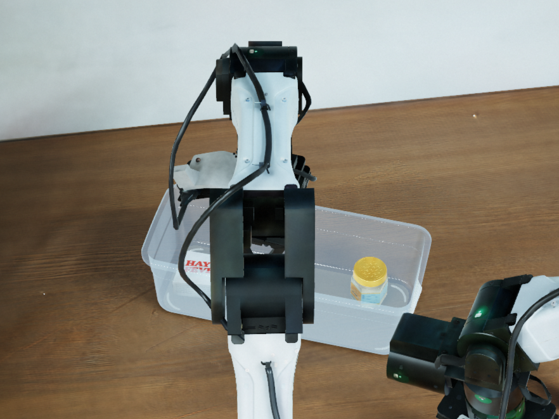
(1) Along the viewing direction, how far away is the point at (105, 342)? Report lengths in feet. Roughly is fine.
Solution: Somewhere near 5 ft.
(2) In this picture, how far from the camera is the point at (135, 224)? Report lengths in feet. Roughly is fine.
Solution: I'd say 6 ft.
(3) What distance is the point at (71, 195) from the camera at? Report lengths in feet. Roughly is fine.
Solution: The camera is 6 ft from the point at (71, 195).
(4) Report the depth value at the point at (357, 354). Report lengths in feet. Roughly is fine.
Solution: About 5 ft.
